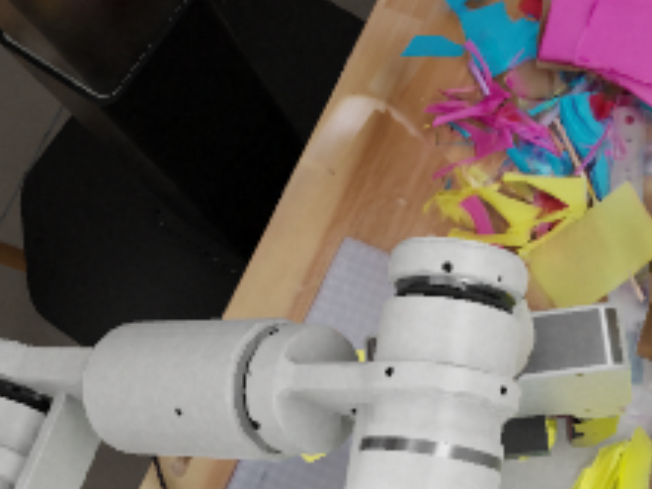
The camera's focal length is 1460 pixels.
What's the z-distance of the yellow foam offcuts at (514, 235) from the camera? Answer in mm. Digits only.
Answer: 1177
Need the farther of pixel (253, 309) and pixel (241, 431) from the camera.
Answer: pixel (253, 309)
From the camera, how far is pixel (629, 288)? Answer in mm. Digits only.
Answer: 1145
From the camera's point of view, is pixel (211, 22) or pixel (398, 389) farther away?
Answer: pixel (211, 22)
